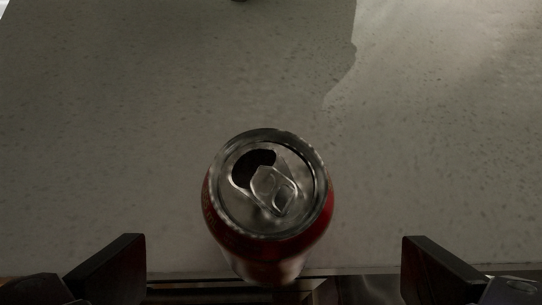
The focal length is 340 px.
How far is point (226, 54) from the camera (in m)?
0.348
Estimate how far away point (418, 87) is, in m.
0.331
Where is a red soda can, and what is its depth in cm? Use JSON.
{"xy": [249, 217], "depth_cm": 14.7}
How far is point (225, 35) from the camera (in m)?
0.360
